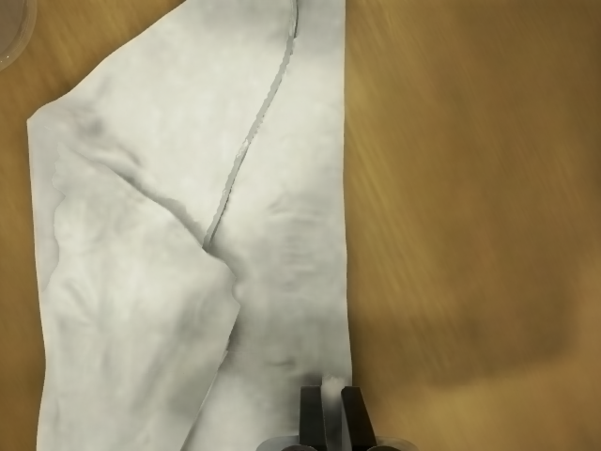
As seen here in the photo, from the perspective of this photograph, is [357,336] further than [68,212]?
Yes

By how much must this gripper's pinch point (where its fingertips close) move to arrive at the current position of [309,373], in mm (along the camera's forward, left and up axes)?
(2, 7, 13)

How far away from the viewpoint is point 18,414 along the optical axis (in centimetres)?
15.7

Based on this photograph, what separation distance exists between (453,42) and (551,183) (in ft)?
0.200

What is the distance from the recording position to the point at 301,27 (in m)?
0.141

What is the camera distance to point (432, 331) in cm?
15.0

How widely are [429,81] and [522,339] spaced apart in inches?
3.92

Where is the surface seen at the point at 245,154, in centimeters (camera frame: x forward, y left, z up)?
(14.6, 2.0, 2.5)

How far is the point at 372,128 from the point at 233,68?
2.11 inches

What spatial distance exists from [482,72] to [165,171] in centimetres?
11.6

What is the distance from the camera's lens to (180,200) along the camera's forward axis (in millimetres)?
142

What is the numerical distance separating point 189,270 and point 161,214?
2.1 cm

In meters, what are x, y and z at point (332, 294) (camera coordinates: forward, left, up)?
(0.146, -0.012, -0.025)

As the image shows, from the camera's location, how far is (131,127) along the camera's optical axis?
5.53 inches

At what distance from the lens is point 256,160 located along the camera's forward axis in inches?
5.74

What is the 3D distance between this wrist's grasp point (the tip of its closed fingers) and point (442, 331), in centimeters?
5.1

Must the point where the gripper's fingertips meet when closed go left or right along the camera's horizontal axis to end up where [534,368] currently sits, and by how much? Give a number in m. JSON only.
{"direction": "right", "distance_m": 0.076}

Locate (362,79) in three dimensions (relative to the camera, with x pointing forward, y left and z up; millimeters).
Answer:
(144, -22, 52)

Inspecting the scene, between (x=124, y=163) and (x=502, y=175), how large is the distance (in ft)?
0.434

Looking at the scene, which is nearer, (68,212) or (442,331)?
(68,212)

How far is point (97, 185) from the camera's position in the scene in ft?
0.431

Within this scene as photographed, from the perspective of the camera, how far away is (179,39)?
5.48 inches

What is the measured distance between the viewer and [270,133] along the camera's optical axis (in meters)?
0.145
